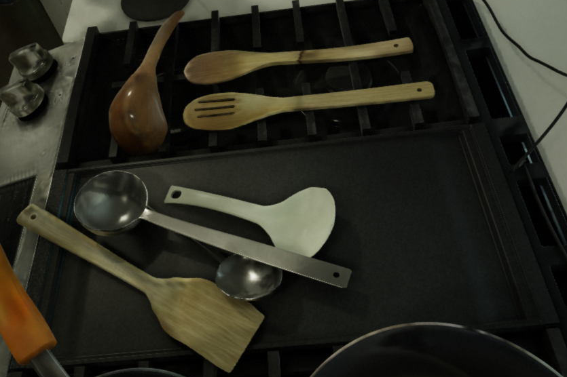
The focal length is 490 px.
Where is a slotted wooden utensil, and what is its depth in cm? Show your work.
Location: (257, 105)
Opposite edges: (182, 114), (434, 93)
Apparent size = √((434 - 182)² + (114 - 93)²) = 253 px
Actual size ≈ 29.8 cm
Depth = focal length · actual size / apparent size = 490 · 29.8 / 253 = 57.7 cm
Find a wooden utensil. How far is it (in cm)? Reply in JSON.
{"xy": [215, 313], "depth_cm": 45.9}
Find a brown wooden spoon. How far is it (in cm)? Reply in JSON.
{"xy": [138, 130], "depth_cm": 56.1}
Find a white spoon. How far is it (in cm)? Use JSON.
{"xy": [310, 223], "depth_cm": 50.2}
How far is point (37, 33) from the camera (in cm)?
135.2
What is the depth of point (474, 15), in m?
0.662
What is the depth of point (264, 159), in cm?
56.2
